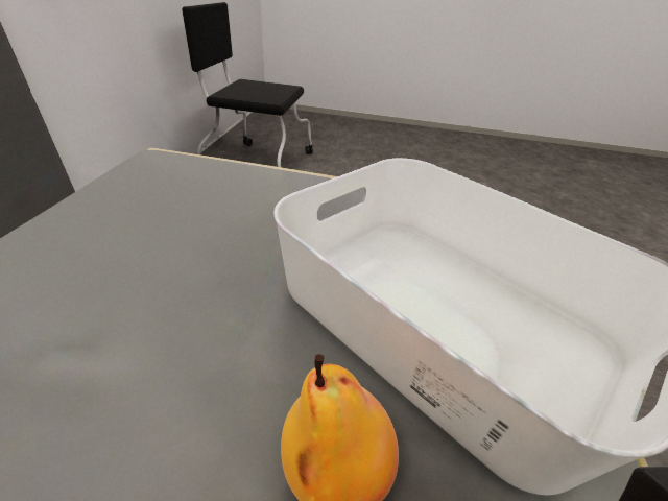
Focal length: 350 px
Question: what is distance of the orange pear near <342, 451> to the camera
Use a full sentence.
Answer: The range from the camera to the orange pear near <342, 451> is 17.8 cm.

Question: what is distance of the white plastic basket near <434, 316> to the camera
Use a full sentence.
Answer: The range from the camera to the white plastic basket near <434, 316> is 33.6 cm.

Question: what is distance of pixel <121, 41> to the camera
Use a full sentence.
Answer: The range from the camera to pixel <121, 41> is 149.7 cm.

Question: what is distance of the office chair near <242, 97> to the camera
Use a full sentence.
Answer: The range from the camera to the office chair near <242, 97> is 183.9 cm.

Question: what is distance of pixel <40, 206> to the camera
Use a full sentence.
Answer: The range from the camera to pixel <40, 206> is 113.2 cm.

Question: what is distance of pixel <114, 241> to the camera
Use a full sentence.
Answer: The range from the camera to pixel <114, 241> is 39.4 cm.

